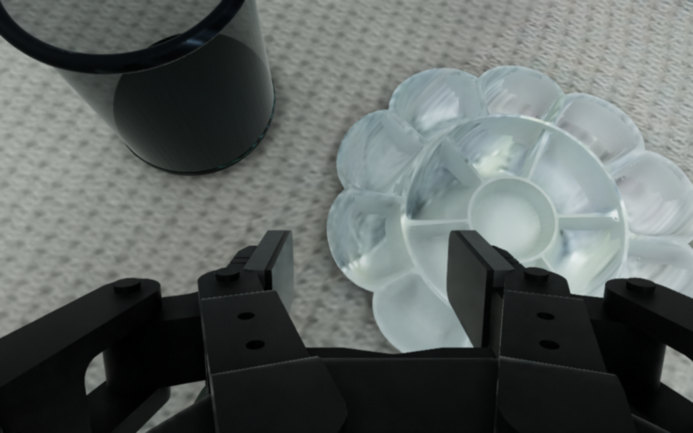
Question: Tell me the distance from the viewpoint to the point at column 614, row 373. Report lengths in metres. Roughly is fine. Number only.
Answer: 0.09

Question: Depth order question: does the point at column 548, row 318 come after the point at column 390, row 242 going away from the camera? Return a boolean.
Answer: false

Question: Need depth of the point at column 398, row 141 from the camera. Report lengths in metres. Roughly is fine. Number only.
Answer: 0.24

